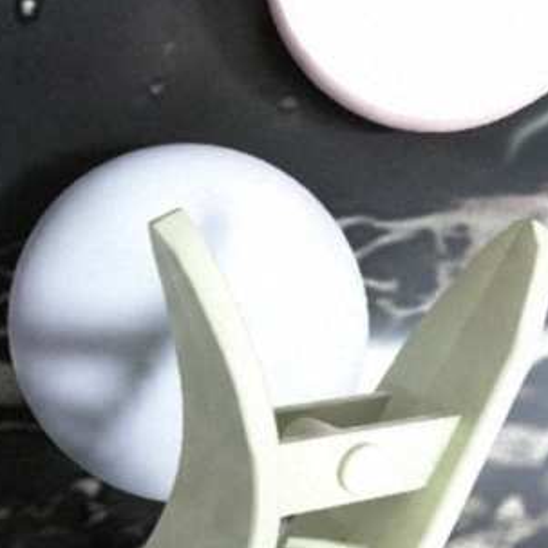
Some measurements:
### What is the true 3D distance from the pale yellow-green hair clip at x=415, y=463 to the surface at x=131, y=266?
Straight line: 7.0 cm.

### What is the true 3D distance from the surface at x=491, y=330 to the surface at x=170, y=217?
Straight line: 2.7 cm.

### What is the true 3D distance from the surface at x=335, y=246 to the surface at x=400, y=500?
Straight line: 7.1 cm.

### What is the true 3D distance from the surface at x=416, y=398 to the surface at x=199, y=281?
Straight line: 2.6 cm.

